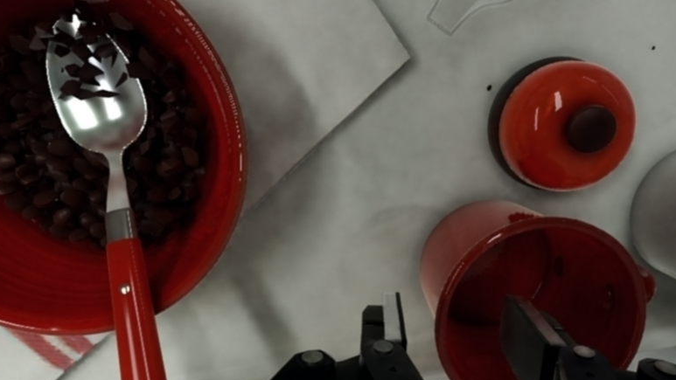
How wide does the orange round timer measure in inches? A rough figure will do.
3

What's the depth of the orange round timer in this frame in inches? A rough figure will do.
8

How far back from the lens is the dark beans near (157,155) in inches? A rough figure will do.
9

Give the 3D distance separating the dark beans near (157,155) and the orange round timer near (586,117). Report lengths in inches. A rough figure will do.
8

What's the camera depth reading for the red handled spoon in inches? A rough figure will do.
7

